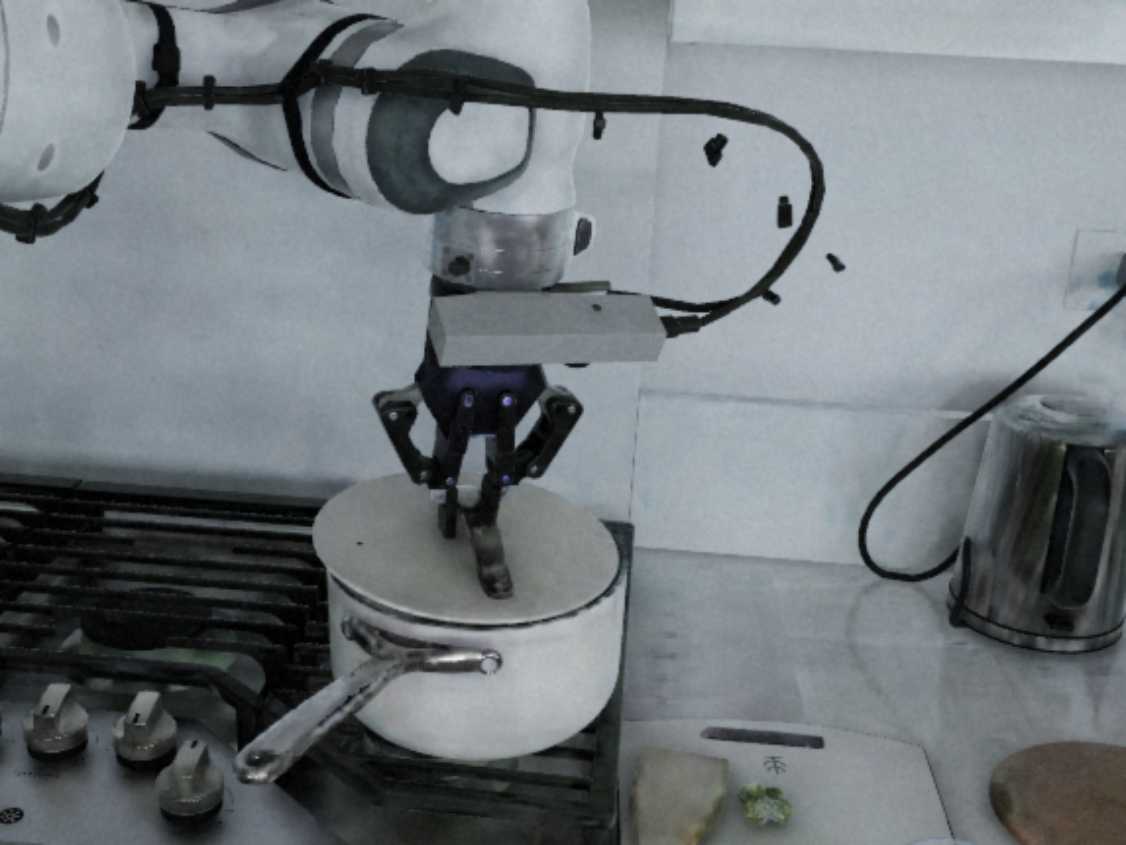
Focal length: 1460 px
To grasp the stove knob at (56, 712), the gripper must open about 41 mm.
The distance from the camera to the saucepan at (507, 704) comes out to 904 mm.
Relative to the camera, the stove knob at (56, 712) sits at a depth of 969 mm.
